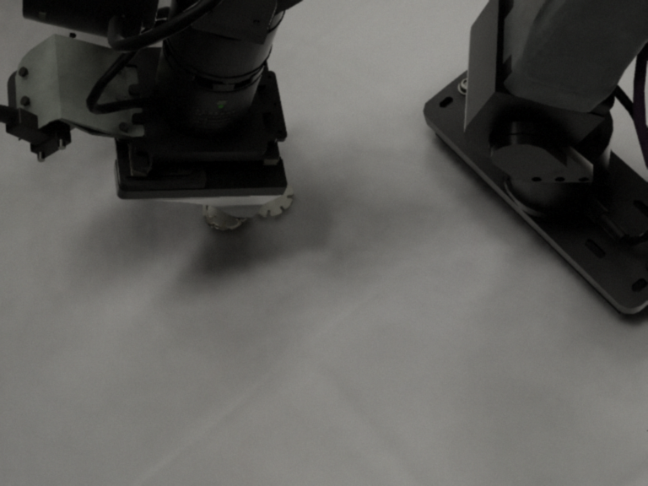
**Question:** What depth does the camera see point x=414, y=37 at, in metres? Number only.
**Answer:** 0.743

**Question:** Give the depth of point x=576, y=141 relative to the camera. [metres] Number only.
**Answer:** 0.544

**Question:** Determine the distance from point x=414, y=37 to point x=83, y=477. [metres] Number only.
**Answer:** 0.390

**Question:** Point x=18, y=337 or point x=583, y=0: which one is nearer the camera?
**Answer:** point x=583, y=0

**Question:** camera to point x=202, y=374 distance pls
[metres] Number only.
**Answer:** 0.667

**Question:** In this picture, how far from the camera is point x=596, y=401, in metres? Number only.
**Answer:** 0.609

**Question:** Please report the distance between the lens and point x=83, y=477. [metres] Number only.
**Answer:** 0.654

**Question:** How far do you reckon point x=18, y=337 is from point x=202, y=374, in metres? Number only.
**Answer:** 0.142

